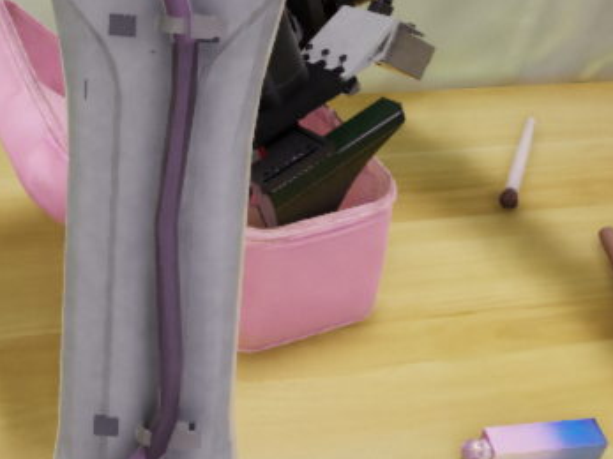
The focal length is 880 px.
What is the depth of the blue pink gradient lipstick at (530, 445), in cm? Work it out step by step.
Physical size ≈ 8.4 cm
Opposite edges: (461, 452), (605, 438)
Size in the image = √((605 - 461)² + (452 - 438)²) = 145 px
Distance = focal length · physical size / size in the image = 880 · 8.4 / 145 = 51.0 cm
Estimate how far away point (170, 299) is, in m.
0.21
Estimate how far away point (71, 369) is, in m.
0.23
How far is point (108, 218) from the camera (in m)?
0.22
